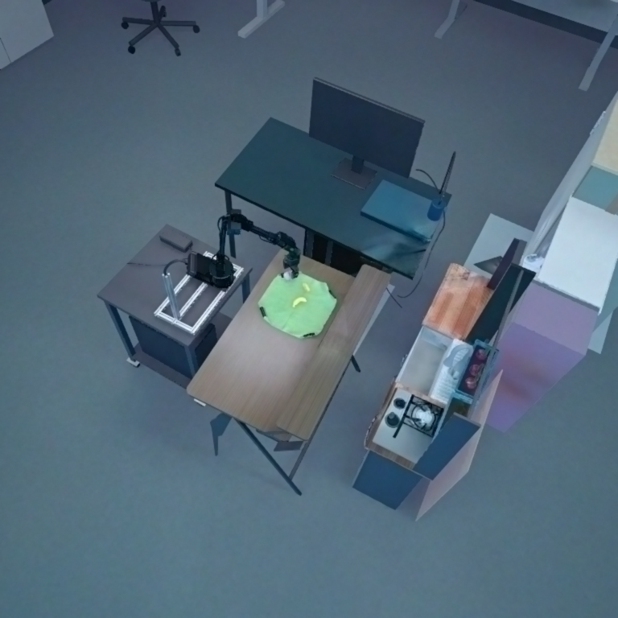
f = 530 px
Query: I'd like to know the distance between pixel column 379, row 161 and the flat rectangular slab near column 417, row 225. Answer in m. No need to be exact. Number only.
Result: 0.4
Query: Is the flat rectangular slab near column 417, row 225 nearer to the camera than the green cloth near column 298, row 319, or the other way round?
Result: green cloth
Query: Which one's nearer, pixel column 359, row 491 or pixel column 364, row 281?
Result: pixel column 364, row 281
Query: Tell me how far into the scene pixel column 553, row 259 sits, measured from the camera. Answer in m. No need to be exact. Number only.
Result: 2.3
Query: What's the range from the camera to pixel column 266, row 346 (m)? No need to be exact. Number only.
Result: 2.1
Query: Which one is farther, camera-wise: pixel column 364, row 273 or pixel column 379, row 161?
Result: pixel column 379, row 161
